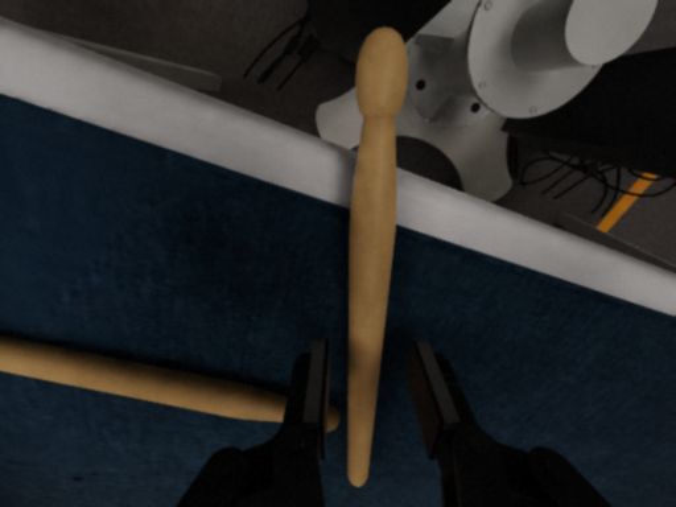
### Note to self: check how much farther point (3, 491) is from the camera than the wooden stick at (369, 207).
Just about 12.4 centimeters.

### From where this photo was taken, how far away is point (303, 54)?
Roughly 65.3 centimeters from the viewpoint.

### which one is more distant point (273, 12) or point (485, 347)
Point (273, 12) is the more distant one.

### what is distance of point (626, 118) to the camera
The depth is 42.6 centimeters.

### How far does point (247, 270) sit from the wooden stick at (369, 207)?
Looks like 6.1 centimeters.

